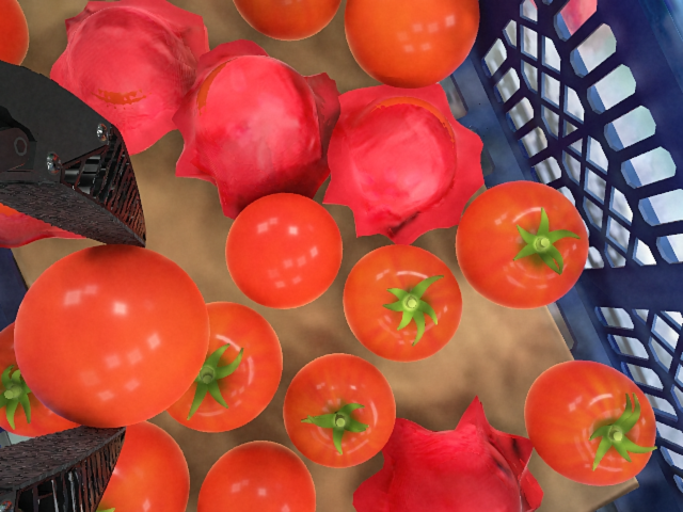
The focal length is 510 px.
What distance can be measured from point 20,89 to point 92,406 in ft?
0.30

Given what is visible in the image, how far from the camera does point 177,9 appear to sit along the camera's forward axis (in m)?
0.29

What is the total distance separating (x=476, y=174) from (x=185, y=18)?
187mm

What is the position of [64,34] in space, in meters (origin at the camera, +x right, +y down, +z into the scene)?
(-0.165, -0.132, 0.305)

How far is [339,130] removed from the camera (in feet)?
0.93

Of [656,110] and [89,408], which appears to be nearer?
[89,408]

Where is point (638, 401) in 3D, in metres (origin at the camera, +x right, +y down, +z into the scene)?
(0.137, 0.067, 0.236)

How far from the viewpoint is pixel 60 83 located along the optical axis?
28.2 centimetres

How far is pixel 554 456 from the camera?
251 millimetres

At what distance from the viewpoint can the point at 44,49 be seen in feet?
1.00

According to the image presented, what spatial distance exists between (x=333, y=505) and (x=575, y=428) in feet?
0.45

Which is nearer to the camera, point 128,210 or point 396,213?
point 128,210

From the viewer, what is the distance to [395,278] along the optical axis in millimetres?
245

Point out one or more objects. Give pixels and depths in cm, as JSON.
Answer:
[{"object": "red tomato", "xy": [121, 334], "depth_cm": 15.2}, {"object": "blue crate", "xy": [662, 32], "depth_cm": 17.2}]

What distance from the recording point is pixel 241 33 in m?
0.31

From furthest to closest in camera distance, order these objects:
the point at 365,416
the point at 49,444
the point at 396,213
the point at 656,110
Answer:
the point at 396,213 > the point at 365,416 > the point at 656,110 > the point at 49,444

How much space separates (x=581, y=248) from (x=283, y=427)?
7.31 inches

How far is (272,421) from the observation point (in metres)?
0.29
